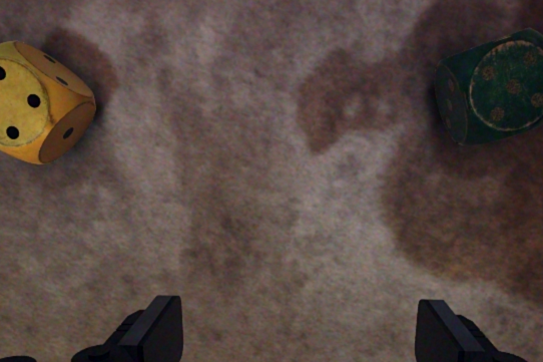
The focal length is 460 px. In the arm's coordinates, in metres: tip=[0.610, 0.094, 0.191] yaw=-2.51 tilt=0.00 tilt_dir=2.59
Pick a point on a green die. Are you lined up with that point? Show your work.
Green die: pixel (518, 86)
Where the gripper would land: (297, 221)
Error right in the picture: about 0.110 m
Error up in the picture: about 0.082 m
Picture right, in the arm's axes = (cos(yaw), sin(yaw)) = (cos(-2.51), sin(-2.51)) = (-0.807, -0.590)
Picture up, in the arm's axes = (-sin(yaw), cos(yaw)) = (0.590, -0.807)
Move = error right * picture right + error up * picture up = 0.110 * (-0.807, -0.590) + 0.082 * (0.590, -0.807) = (-0.040, -0.131) m
Target = tip + move = (0.610, 0.094) + (-0.040, -0.131) = (0.570, -0.037) m
Length of the move = sqrt((-0.040)^2 + (-0.131)^2) = 0.137 m
Lined up (within 0.02 m)? 0.137 >= 0.02, so no
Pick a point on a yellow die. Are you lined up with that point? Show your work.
Yellow die: pixel (20, 103)
Where the gripper would land: (297, 221)
Error right in the picture: about -0.145 m
Error up in the picture: about 0.073 m
Picture right, in the arm's axes = (cos(yaw), sin(yaw)) = (cos(-2.51), sin(-2.51)) = (-0.807, -0.590)
Picture up, in the arm's axes = (-sin(yaw), cos(yaw)) = (0.590, -0.807)
Move = error right * picture right + error up * picture up = -0.145 * (-0.807, -0.590) + 0.073 * (0.590, -0.807) = (0.160, 0.027) m
Target = tip + move = (0.610, 0.094) + (0.160, 0.027) = (0.770, 0.121) m
Length of the move = sqrt(0.160^2 + 0.027^2) = 0.162 m
Lined up (within 0.02 m)? 0.162 >= 0.02, so no
